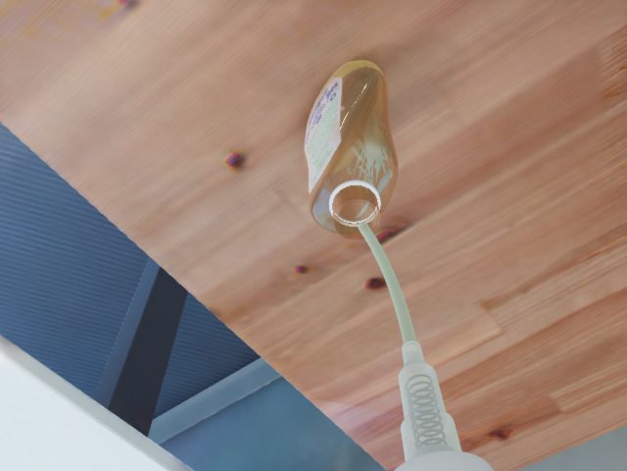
The distance of the clear bottle at (361, 106) from the point at (168, 385) is about 56.0 in.
Along the camera's viewing axis, the point at (82, 83) is 15.1 in out.
Weighing the point at (26, 208) against the clear bottle at (361, 106) for camera distance, the nearer is the clear bottle at (361, 106).
The segment joining the point at (26, 208) and the point at (82, 83) has a length of 40.2 in.
The depth at the point at (456, 227) is 17.5 in.
